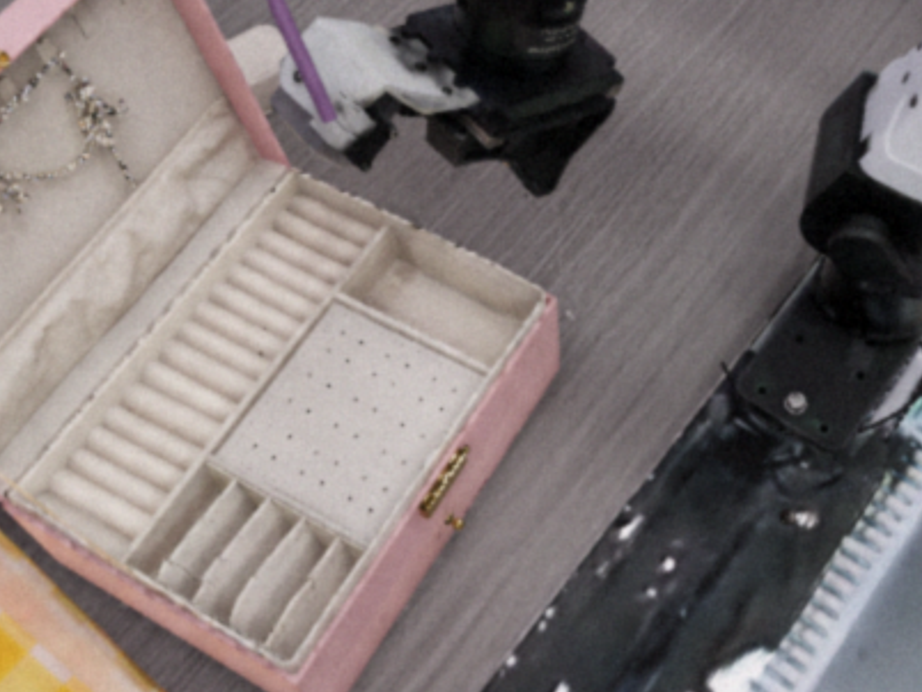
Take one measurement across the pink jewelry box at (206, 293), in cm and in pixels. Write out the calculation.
Real size ≈ 23.2 cm
Opposite edges: (10, 512), (312, 176)
Size in the image = sqrt((312 - 10)^2 + (512 - 176)^2) = 452 px
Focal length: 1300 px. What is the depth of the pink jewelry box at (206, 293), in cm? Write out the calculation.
Depth = focal length * real size / size in the image = 1300 * 23.2 / 452 = 66.7 cm
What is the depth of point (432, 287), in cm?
72.5
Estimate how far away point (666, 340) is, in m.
0.760
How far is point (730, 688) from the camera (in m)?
0.648
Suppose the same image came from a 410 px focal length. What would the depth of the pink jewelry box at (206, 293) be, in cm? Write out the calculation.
Depth = focal length * real size / size in the image = 410 * 23.2 / 452 = 21.0 cm
